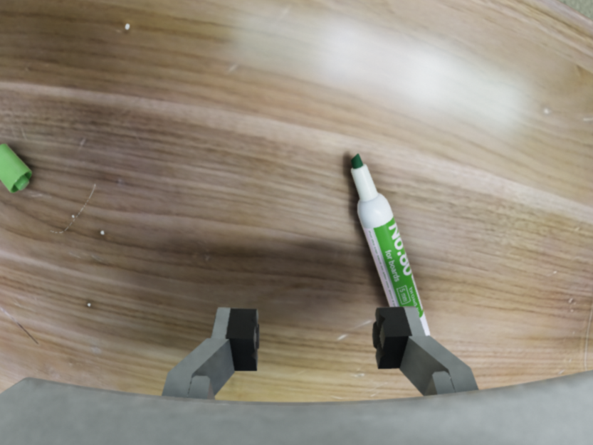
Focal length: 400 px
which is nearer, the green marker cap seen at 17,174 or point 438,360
Point 438,360

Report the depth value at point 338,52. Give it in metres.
About 0.178m

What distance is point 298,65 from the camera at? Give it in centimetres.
About 18.0cm

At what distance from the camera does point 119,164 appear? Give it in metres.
About 0.195m

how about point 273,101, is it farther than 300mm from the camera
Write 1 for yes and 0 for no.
0

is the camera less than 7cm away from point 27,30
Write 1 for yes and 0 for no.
0

